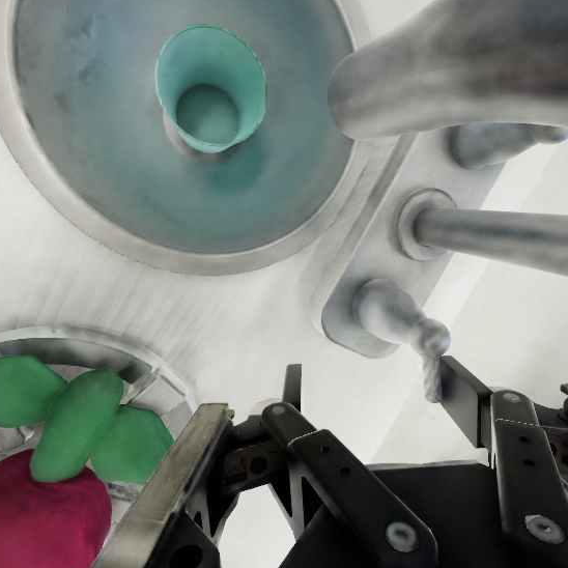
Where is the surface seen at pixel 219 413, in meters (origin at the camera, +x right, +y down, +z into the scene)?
(-0.020, 0.040, 0.107)

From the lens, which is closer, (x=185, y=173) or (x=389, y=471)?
(x=389, y=471)

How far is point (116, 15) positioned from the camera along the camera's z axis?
16.8 cm

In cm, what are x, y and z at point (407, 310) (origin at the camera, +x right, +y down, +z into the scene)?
(5.6, 1.2, 15.1)

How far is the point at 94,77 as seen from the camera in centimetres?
17.5

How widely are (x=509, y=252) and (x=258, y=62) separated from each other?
0.129m

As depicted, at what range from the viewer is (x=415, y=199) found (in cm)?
16.4

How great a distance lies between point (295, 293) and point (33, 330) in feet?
0.397

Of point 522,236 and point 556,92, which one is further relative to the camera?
point 522,236

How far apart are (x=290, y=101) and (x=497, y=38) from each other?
0.602 ft

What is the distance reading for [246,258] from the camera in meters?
0.171

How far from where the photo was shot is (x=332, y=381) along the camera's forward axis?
20.7cm

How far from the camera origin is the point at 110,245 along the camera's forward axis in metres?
0.156

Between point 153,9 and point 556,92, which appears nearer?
point 556,92

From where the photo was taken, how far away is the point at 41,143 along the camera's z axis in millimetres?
142

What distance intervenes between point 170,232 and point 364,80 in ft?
0.457

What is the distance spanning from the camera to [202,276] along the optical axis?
17.2cm
